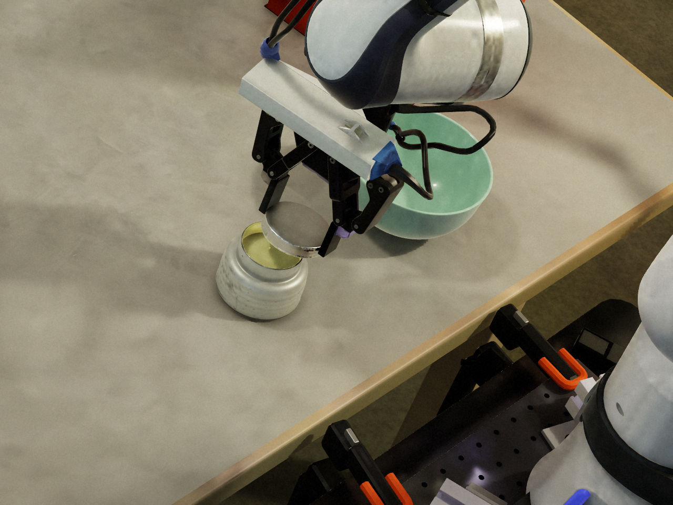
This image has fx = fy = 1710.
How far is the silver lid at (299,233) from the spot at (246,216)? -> 0.12 m
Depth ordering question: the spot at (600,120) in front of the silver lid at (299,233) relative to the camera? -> no
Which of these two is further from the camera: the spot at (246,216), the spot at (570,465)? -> the spot at (246,216)
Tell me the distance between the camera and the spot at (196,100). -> 1.74 m
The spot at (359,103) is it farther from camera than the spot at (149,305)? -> no
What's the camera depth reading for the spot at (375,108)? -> 1.42 m
